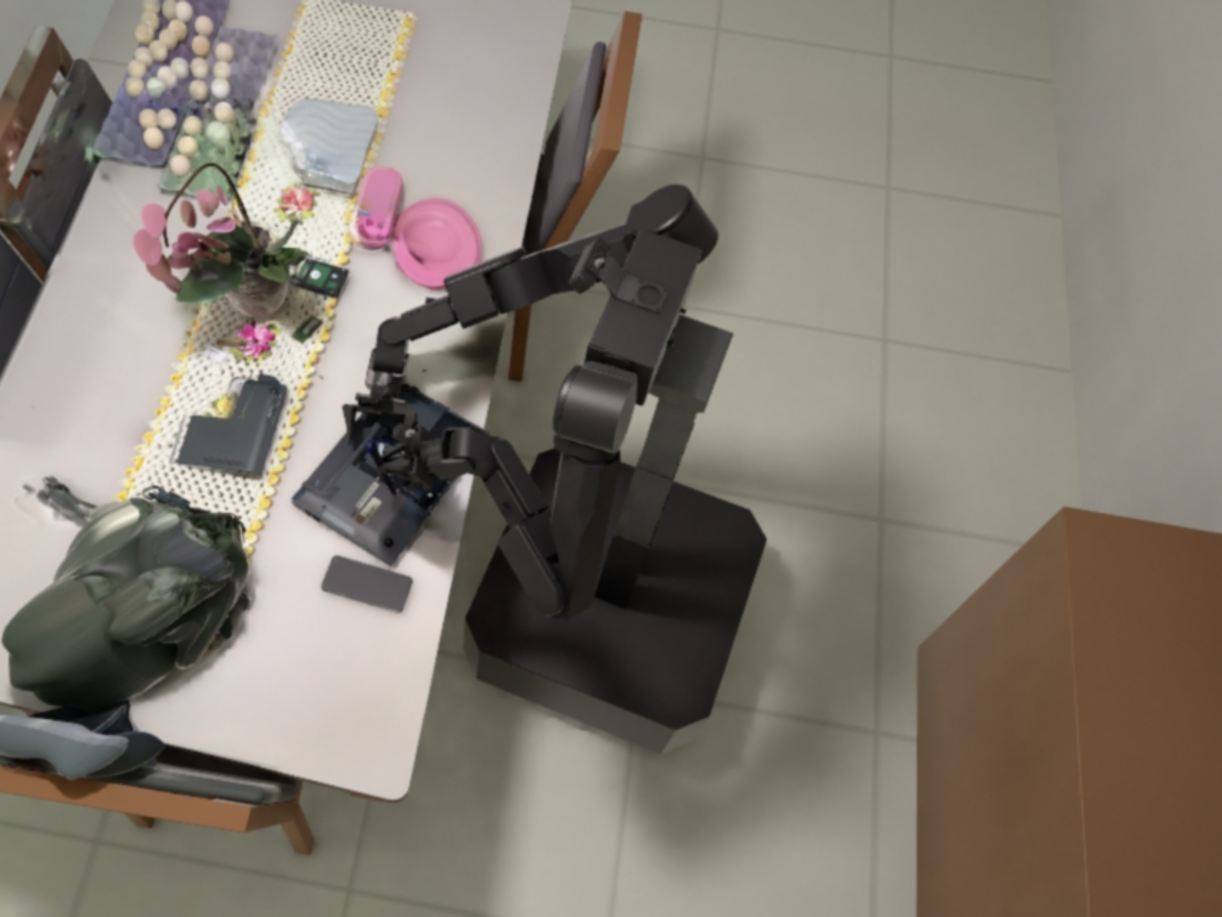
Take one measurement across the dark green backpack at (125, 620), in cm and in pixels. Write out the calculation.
Physical size ~ 40.5 cm
Edge pixels: (103, 707), (159, 487)
Apparent size = sqrt((159 - 103)**2 + (707 - 487)**2) = 227 px
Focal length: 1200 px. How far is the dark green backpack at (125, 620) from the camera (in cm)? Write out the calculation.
Distance from the camera = focal length * physical size / apparent size = 1200 * 40.5 / 227 = 214.1 cm
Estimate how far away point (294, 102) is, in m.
2.888
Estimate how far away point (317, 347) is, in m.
2.555
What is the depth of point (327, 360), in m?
2.544
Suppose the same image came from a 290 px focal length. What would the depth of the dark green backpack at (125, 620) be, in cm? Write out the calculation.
Distance from the camera = focal length * physical size / apparent size = 290 * 40.5 / 227 = 51.7 cm
